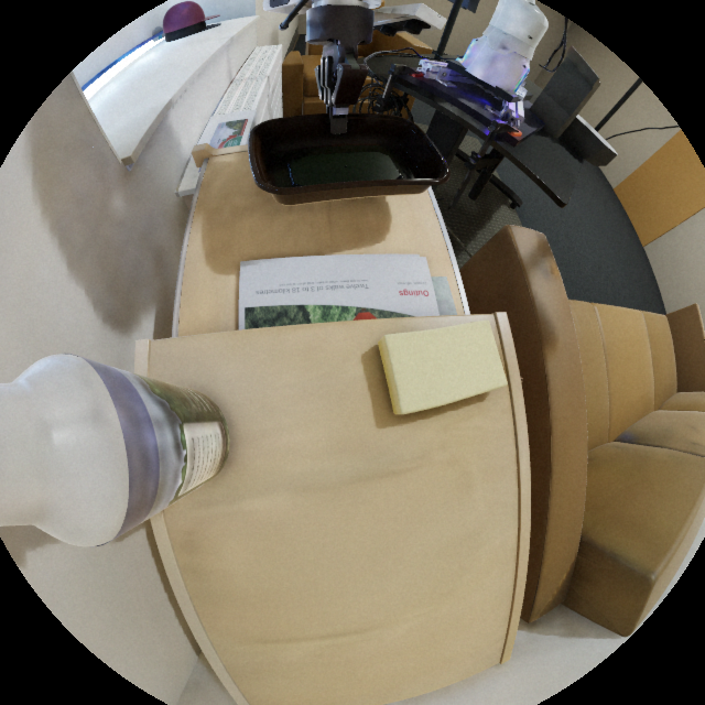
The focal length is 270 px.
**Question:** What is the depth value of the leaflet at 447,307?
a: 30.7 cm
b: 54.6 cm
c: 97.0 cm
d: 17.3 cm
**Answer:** a

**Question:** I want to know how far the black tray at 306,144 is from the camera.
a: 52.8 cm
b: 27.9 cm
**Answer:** b

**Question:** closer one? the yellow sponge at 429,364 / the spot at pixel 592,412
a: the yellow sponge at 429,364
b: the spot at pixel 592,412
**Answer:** a

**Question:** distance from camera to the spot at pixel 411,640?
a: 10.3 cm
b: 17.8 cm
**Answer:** b

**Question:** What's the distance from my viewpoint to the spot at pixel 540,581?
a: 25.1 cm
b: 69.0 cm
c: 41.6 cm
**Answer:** a

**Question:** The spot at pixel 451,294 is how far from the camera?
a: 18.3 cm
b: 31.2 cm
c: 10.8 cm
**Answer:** b

